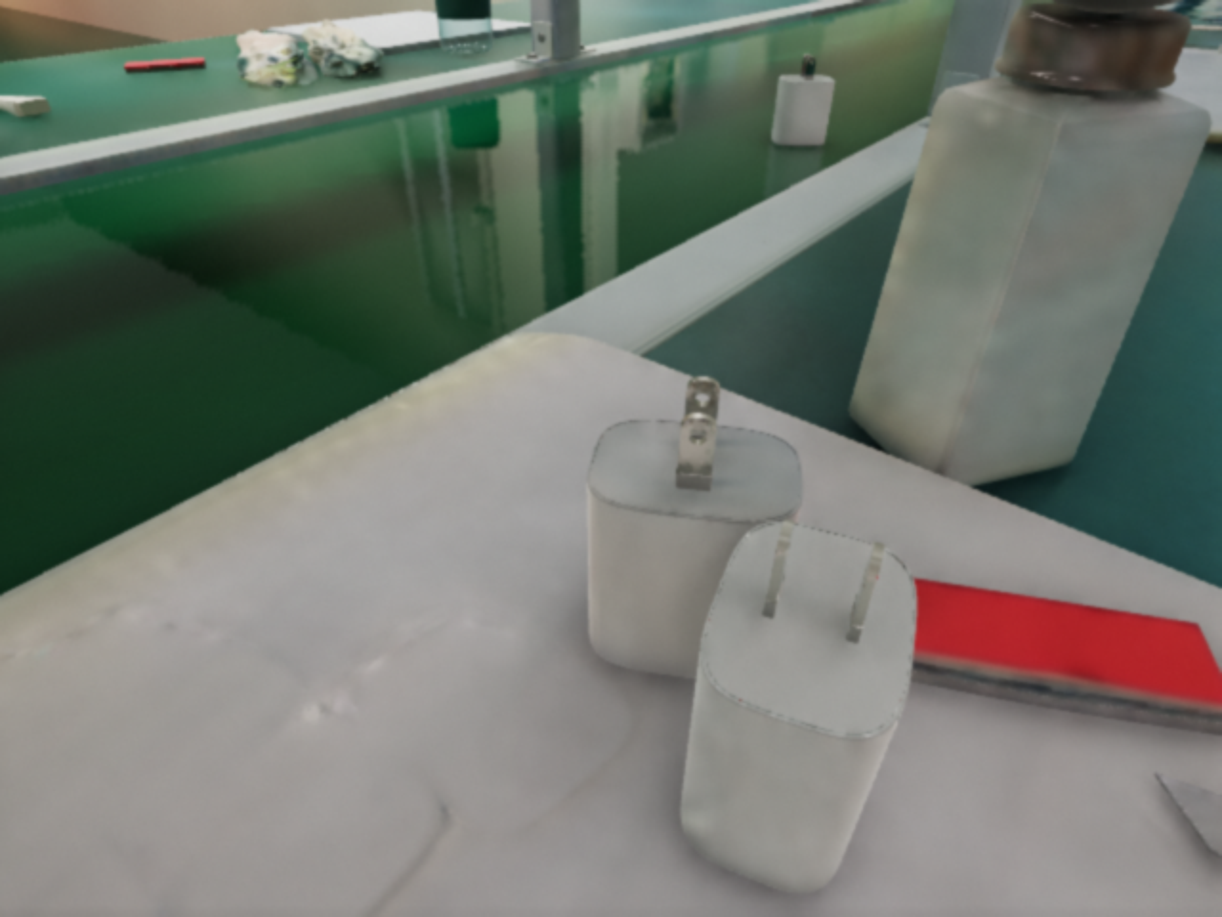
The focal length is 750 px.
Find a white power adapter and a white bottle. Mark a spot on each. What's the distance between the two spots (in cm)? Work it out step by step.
White power adapter: pixel (665, 511), depth ≈ 13.5 cm
White bottle: pixel (959, 314), depth ≈ 20.5 cm
Offset across the image ≈ 9.9 cm
Depth offset = 20.5 - 13.5 = 7.0 cm
Distance = √(offset across the image² + depth offset²) = √(9.9² + 7.0²) = 12.1 cm
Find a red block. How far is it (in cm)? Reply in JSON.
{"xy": [1150, 675], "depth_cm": 15.5}
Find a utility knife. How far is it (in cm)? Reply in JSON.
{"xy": [1205, 814], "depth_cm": 13.5}
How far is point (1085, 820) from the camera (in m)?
0.137
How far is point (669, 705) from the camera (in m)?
0.156
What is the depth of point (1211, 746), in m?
0.149
